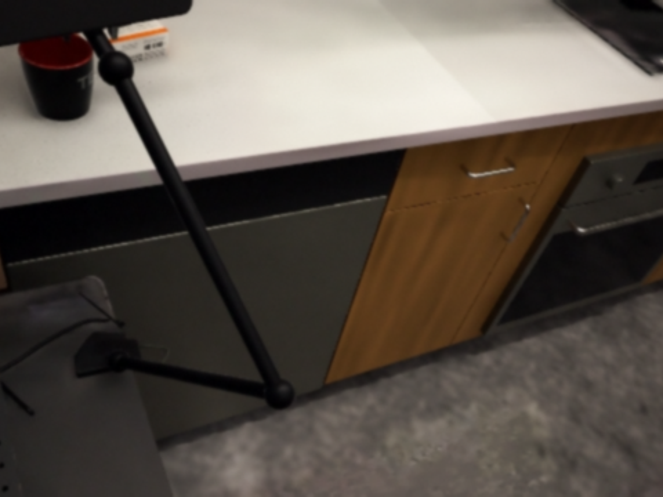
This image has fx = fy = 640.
the spot at (x=351, y=93) distance from viewpoint ... 102.6 centimeters
the spot at (x=276, y=98) distance from viewpoint ... 97.4 centimeters
measured distance the spot at (x=131, y=336) to the spot at (x=328, y=58) ... 57.5 centimeters
distant one of the spot at (x=328, y=58), the spot at (x=608, y=25) ... the spot at (x=608, y=25)
estimated depth of the spot at (x=131, y=336) ... 107.4 centimeters
the spot at (x=558, y=124) camera depth ... 113.6 centimeters
dist the spot at (x=558, y=124) to the spot at (x=276, y=98) ... 51.0 centimeters
